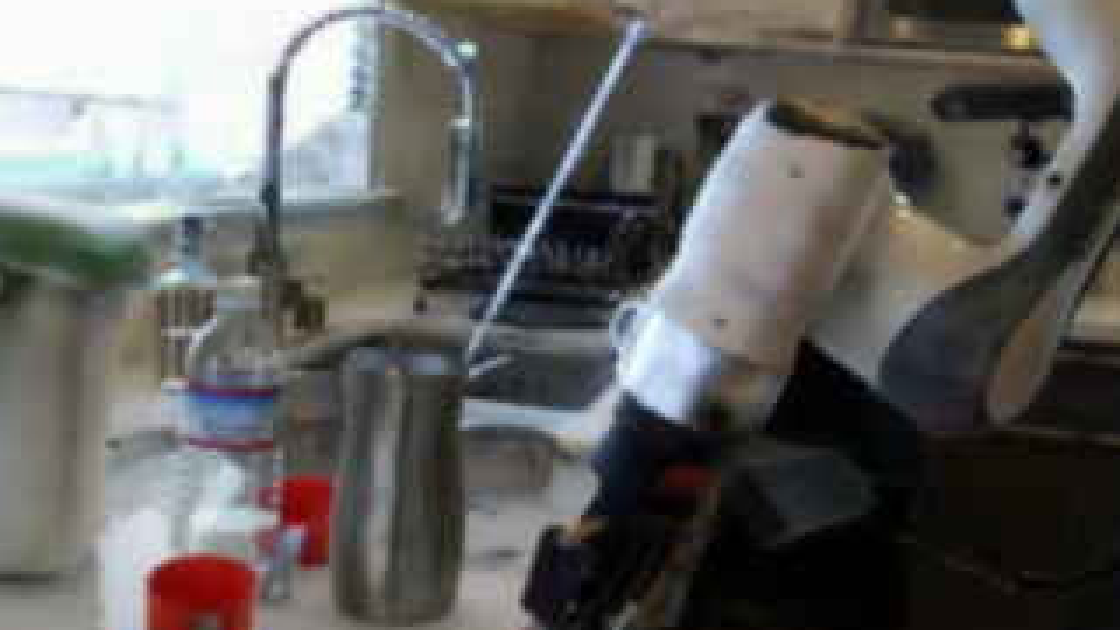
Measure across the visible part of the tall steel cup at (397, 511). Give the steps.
Actual span ≈ 15.8 cm
Edges: (393, 626), (403, 371)
Apparent span = √((403 − 393)² + (626 − 371)²) = 255 px
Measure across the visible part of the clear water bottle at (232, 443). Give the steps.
Actual span ≈ 6.0 cm
Edges: (185, 443), (282, 445)
Apparent span = √((282 − 185)² + (445 − 443)²) = 97 px
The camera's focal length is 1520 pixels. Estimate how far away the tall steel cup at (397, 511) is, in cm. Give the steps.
Distance from the camera = focal length × actual span / apparent span = 1520 × 15.8 / 255 = 94.2 cm
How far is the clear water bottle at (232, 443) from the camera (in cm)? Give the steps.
Distance from the camera = focal length × actual span / apparent span = 1520 × 6.0 / 97 = 94.0 cm
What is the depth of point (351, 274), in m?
2.47
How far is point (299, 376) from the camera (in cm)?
134.0
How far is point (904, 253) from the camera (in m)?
0.82
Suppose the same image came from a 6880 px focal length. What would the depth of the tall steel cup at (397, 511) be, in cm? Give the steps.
Distance from the camera = focal length × actual span / apparent span = 6880 × 15.8 / 255 = 426.3 cm
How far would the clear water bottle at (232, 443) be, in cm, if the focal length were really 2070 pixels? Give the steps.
Distance from the camera = focal length × actual span / apparent span = 2070 × 6.0 / 97 = 128.0 cm
